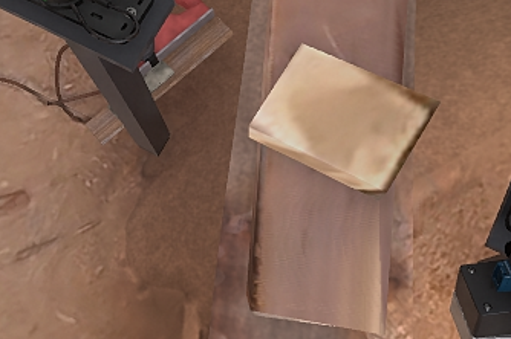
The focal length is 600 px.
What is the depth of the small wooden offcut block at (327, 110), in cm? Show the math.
Real size ≈ 13.4 cm
Edges: (275, 85), (411, 152)
Size in the image = √((411 − 275)² + (152 − 85)²) = 152 px
Distance from the camera = focal length × real size / size in the image = 600 × 13.4 / 152 = 52.9 cm
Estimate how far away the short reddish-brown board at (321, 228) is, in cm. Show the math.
Real size ≈ 13.2 cm
Edges: (315, 321), (325, 174)
Size in the image = √((325 − 315)² + (321 − 174)²) = 147 px
Distance from the camera = focal length × real size / size in the image = 600 × 13.2 / 147 = 53.9 cm
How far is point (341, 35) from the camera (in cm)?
61.0
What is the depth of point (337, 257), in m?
0.54
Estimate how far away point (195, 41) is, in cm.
120.1
